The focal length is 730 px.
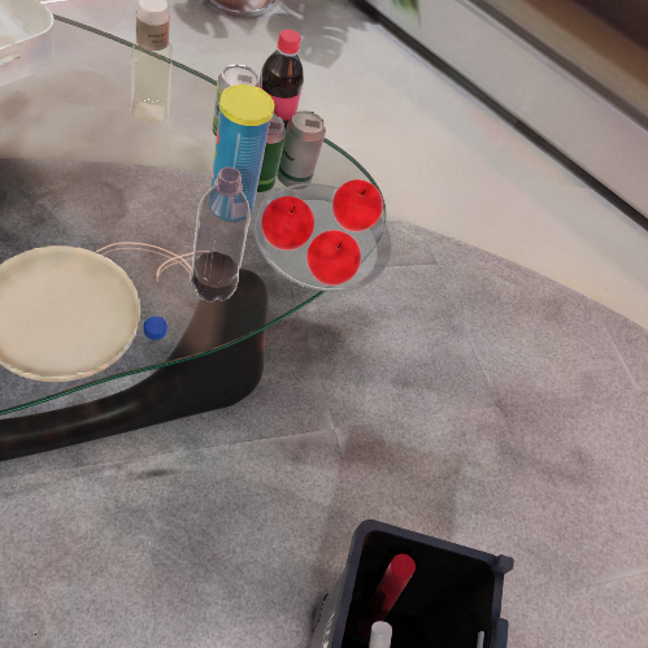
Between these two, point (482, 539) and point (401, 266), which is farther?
point (401, 266)

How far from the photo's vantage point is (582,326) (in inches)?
64.77

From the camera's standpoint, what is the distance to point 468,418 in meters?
1.44

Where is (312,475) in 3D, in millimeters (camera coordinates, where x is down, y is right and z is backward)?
(268, -21, -1307)

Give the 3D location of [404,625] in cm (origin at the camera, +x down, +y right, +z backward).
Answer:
(46.1, 12.4, -114.3)

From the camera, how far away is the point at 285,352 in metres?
1.44

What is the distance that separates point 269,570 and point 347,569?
1.098ft

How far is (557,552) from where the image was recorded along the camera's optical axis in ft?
4.36

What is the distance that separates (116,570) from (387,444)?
517 millimetres

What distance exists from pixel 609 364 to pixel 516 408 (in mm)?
278

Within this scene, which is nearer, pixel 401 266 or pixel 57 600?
pixel 57 600

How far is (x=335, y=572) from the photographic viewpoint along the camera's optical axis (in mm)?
1223

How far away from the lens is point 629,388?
1574mm

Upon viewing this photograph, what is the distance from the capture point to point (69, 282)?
963 millimetres

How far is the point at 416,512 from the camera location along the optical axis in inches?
51.63

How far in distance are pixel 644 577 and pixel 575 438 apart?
0.903ft

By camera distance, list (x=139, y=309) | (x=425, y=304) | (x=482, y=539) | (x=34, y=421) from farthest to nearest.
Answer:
(x=425, y=304), (x=482, y=539), (x=34, y=421), (x=139, y=309)
